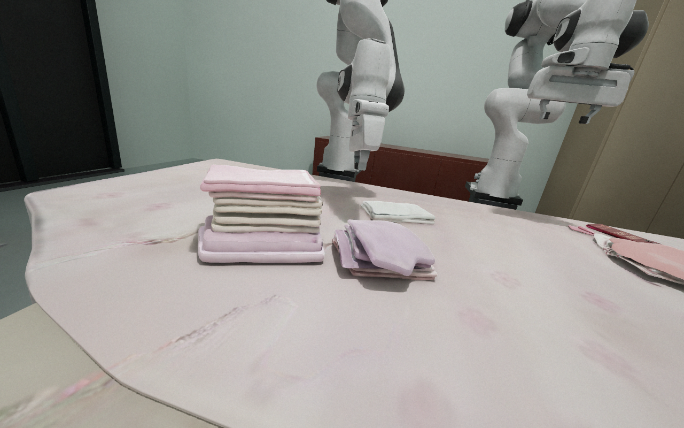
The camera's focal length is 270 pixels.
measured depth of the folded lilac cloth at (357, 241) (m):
0.454
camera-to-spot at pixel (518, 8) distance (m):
0.956
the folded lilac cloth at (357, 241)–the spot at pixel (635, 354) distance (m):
0.395
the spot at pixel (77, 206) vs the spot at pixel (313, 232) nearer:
spot at pixel (313, 232)
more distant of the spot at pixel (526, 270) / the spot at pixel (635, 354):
spot at pixel (526, 270)
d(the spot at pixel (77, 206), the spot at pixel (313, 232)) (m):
0.537
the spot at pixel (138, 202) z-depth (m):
0.625
